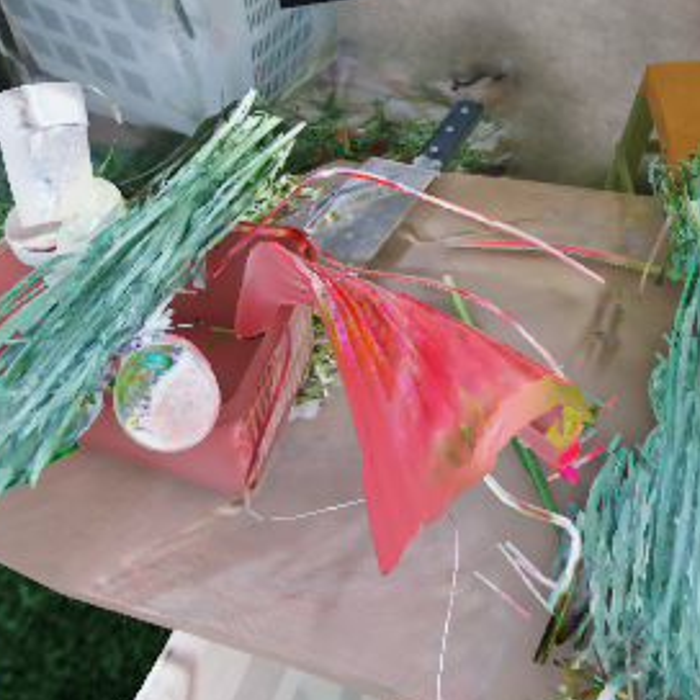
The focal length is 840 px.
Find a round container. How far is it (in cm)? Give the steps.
Position in the image: (171, 387)
Edge pixels: (141, 347), (190, 444)
Size in the image = sqrt((190 - 141)^2 + (444 - 347)^2) = 109 px
Actual size ≈ 5.6 cm
Depth = focal length * actual size / size in the image = 840 * 5.6 / 109 = 43.2 cm
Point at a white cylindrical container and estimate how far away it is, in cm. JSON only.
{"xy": [29, 147], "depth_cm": 54.2}
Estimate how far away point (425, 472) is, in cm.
30.2
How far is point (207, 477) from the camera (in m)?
0.531
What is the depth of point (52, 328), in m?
0.506
